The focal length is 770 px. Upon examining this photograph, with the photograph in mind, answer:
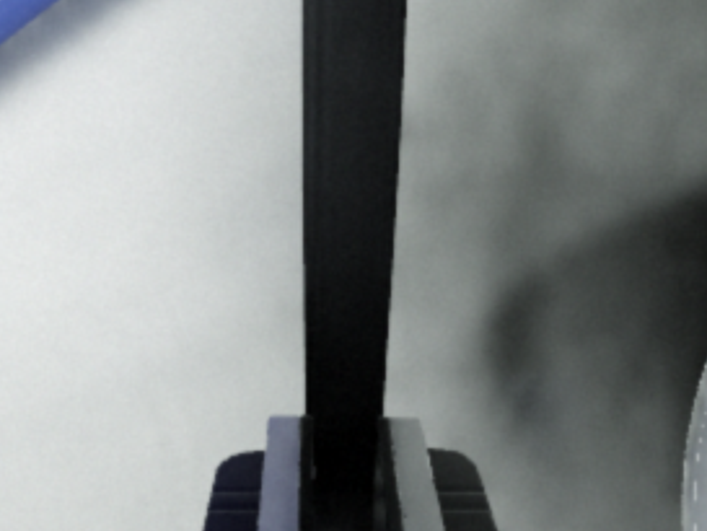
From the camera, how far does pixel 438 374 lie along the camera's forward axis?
0.235 metres

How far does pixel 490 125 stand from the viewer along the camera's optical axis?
21.3cm

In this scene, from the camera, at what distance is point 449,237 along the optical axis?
8.73 inches

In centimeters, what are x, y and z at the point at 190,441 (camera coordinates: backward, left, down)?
(-23.4, 5.0, 5.4)

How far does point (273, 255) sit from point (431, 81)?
65mm

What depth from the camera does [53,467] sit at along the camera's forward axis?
0.762 feet

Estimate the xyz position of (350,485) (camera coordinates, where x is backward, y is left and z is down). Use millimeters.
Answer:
(-117, 1, 34)

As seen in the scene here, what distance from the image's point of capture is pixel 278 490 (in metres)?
0.093

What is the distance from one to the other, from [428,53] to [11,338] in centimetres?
14.2

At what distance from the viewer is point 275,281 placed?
22.1cm

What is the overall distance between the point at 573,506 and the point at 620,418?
0.034 meters

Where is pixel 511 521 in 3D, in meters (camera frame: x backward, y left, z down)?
(-0.254, -0.051, 0.084)

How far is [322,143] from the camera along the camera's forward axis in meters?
0.094

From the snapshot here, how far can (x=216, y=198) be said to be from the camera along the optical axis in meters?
0.212

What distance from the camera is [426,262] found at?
0.733 feet
